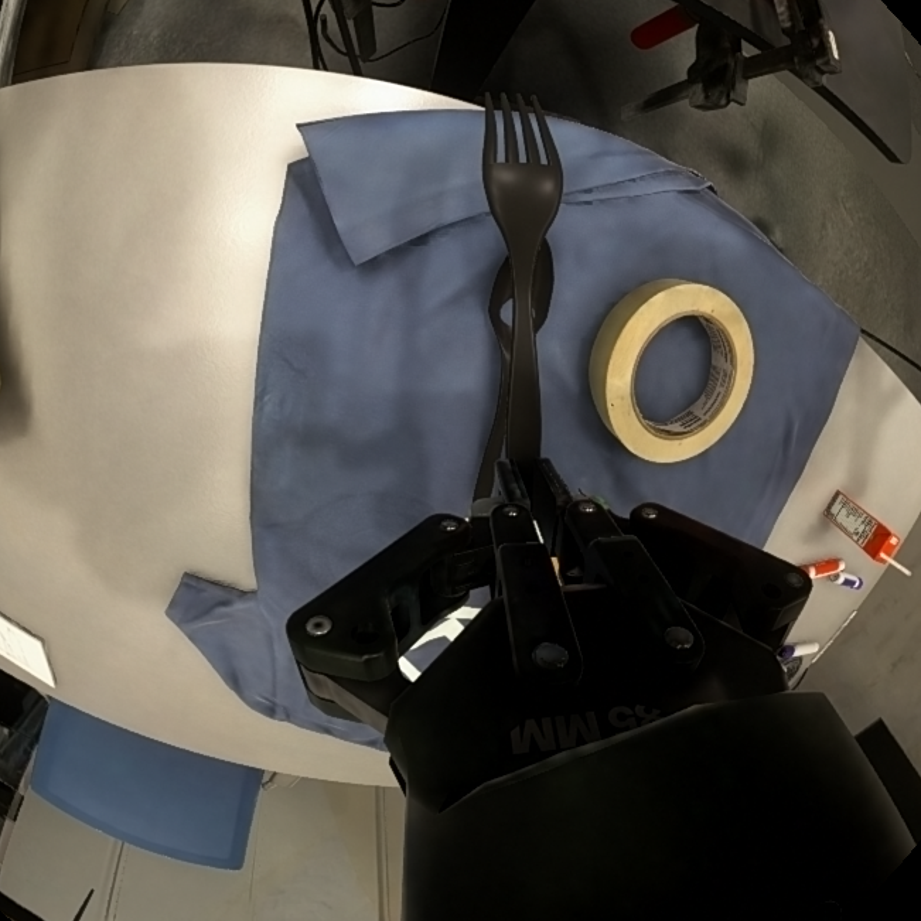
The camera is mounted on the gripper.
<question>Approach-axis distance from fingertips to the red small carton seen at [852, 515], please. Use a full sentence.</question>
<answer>The red small carton seen at [852, 515] lies ahead of the gripper tips, along the gripper axis, by 9.8 centimetres.</answer>
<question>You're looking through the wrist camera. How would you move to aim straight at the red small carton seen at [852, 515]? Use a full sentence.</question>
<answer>In the plane normal to the approach direction, the tool must move to align with the red small carton seen at [852, 515] by 39.2 centimetres right and 9.9 centimetres down.</answer>
